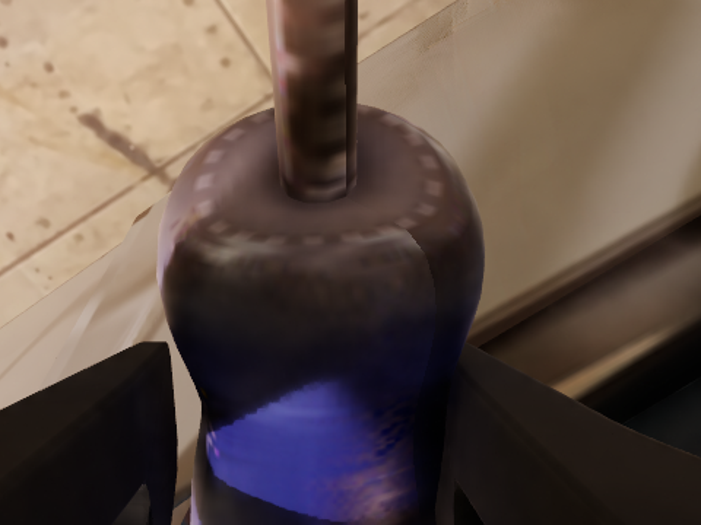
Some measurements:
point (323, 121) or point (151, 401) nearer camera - Point (323, 121).
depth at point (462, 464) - 3 inches.
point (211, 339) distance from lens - 3 inches.
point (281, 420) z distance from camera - 3 inches.
